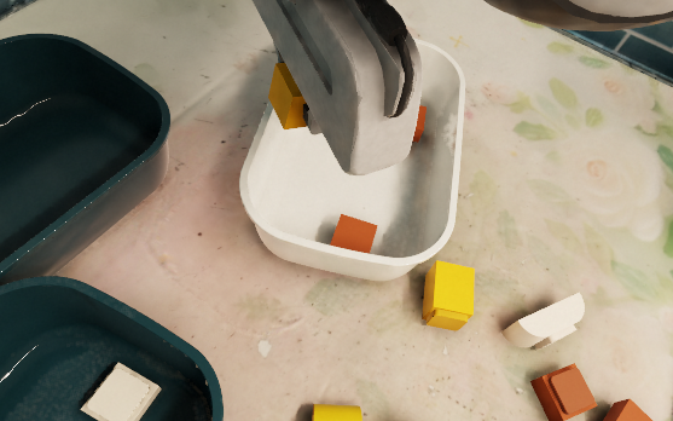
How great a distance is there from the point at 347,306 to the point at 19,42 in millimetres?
329

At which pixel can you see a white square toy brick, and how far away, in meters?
(120, 410), 0.307 meters

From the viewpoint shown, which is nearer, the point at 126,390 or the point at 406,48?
the point at 406,48

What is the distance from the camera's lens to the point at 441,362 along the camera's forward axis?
35.8 centimetres

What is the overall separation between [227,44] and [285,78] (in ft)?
0.757

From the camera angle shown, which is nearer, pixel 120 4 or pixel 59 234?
pixel 59 234

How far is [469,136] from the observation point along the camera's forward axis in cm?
47.7

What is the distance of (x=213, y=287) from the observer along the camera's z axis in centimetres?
36.8

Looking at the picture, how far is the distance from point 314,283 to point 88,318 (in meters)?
0.155

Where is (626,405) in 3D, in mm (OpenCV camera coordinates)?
(213, 143, 331)

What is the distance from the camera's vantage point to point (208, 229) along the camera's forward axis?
0.392 m

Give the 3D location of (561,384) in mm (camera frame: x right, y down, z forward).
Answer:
(165, 127, 334)

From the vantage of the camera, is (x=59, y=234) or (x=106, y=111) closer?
(x=59, y=234)

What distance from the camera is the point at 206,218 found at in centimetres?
39.6

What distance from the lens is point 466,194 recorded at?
0.439 metres

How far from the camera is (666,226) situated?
1.470ft

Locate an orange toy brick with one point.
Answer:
(573, 391)

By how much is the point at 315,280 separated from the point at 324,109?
0.179m

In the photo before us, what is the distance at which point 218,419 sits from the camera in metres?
0.264
